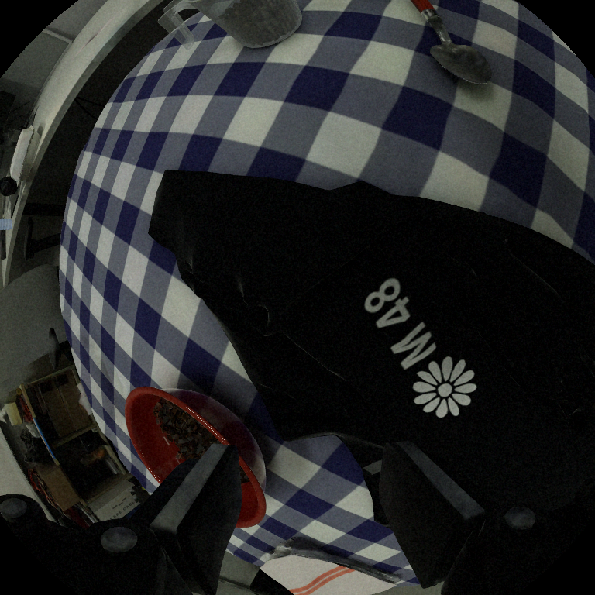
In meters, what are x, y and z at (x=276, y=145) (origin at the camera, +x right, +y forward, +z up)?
(-0.016, 0.166, 0.113)

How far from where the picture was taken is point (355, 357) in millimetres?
143

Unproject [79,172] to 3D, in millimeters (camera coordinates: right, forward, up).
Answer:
(-369, 281, 212)

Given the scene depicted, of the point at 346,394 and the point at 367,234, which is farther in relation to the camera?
the point at 346,394

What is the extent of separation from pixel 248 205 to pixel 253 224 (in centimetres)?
2.0

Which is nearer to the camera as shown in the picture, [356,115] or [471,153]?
[471,153]

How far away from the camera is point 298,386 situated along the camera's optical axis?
0.535 feet

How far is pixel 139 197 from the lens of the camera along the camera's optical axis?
223 millimetres

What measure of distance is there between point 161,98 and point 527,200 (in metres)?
0.36

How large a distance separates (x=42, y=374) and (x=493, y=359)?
77.37 inches

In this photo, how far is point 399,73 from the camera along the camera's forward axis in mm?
126

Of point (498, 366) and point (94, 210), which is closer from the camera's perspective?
point (498, 366)

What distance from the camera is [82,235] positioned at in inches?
11.10

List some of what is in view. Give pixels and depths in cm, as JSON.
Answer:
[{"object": "red handled spoon", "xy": [452, 60], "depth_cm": 10.6}, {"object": "white towel", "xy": [352, 577], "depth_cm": 18.3}]

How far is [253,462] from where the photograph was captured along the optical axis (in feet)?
0.53

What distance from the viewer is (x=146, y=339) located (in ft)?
0.80

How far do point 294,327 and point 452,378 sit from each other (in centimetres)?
9.9

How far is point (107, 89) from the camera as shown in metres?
0.81
